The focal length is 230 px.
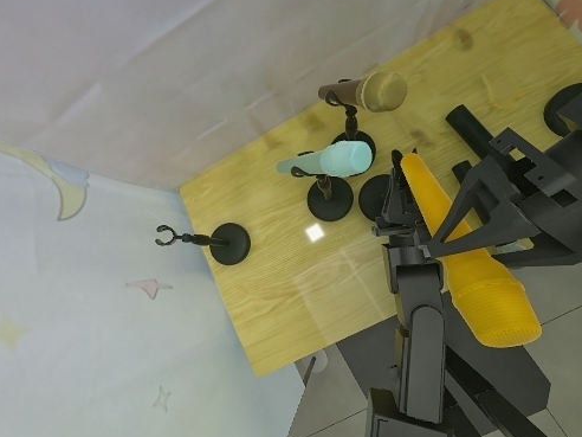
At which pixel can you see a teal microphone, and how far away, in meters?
[337, 165], 0.287 meters

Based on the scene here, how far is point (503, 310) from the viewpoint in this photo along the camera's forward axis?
5.74 inches

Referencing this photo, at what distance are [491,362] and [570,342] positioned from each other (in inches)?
19.05

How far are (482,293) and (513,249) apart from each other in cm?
37.5

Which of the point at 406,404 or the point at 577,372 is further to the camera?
the point at 577,372

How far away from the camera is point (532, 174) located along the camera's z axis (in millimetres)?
135

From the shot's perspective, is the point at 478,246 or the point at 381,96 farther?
the point at 381,96

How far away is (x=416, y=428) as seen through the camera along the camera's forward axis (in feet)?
0.918

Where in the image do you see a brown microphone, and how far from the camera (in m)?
(393, 91), 0.271 m

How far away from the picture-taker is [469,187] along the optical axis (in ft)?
0.611

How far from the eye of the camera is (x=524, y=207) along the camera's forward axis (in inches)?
5.81

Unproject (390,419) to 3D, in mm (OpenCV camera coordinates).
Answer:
(137, 276, 289)

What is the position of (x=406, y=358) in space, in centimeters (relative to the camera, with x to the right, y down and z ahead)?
(16.8, 20.4, 31.3)

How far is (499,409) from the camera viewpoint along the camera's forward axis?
18.13 inches

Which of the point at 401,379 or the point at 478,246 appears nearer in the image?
the point at 478,246

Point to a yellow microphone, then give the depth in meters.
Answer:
(473, 284), 0.163 meters

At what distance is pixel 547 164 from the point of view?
0.131 metres

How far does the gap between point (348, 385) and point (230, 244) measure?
3.444ft

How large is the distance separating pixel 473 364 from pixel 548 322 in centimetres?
48.4

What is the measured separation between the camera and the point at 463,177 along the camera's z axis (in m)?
0.472

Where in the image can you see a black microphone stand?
[231, 251]
